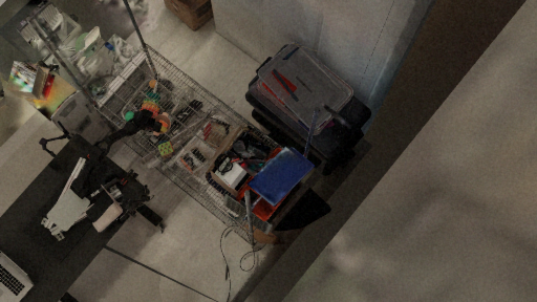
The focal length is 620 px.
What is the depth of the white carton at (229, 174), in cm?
342.3
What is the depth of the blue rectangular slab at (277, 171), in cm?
334.8
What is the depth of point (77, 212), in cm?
363.4
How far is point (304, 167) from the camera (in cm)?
333.1
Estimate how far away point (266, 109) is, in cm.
403.2
